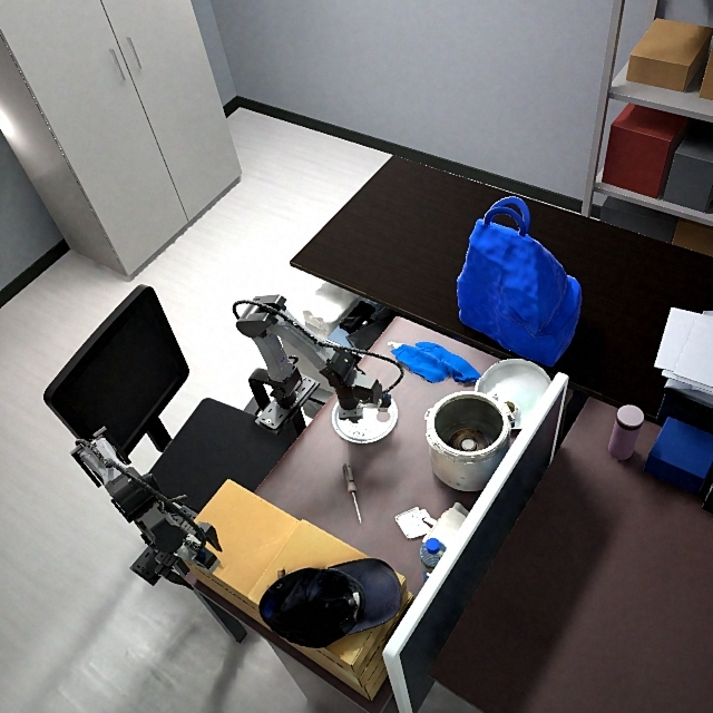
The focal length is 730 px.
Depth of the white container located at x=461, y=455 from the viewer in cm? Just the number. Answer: 179
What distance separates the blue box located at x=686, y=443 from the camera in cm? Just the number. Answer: 185
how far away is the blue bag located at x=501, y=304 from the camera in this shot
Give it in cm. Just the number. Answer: 205
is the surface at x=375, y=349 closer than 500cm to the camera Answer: yes
